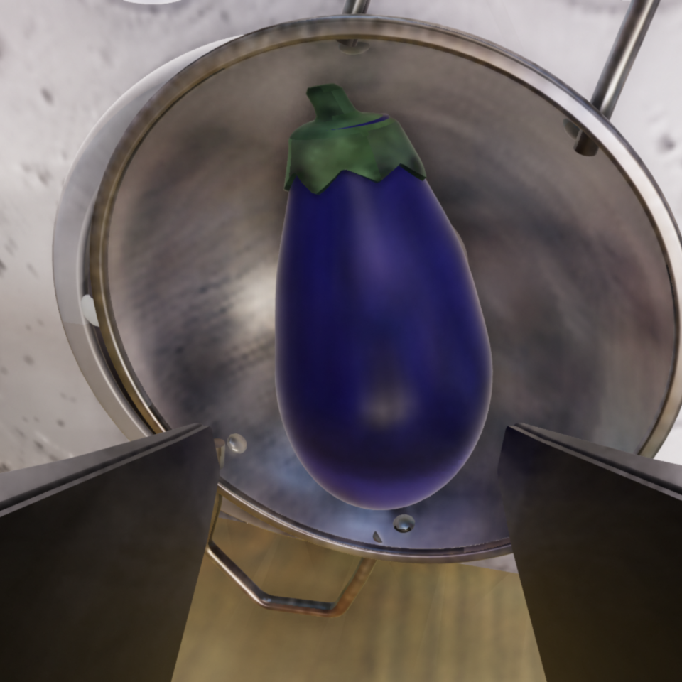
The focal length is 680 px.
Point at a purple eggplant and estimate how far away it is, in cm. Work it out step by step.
Location: (359, 236)
Opposite edges: (383, 113), (383, 509)
Span in the image = 509 - 113 = 396 px
Actual span ≈ 6.4 cm
Depth = focal length · actual span / span in the image = 680 · 6.4 / 396 = 11.0 cm
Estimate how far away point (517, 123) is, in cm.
10.4
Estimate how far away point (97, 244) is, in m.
0.113
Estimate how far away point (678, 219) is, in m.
0.140
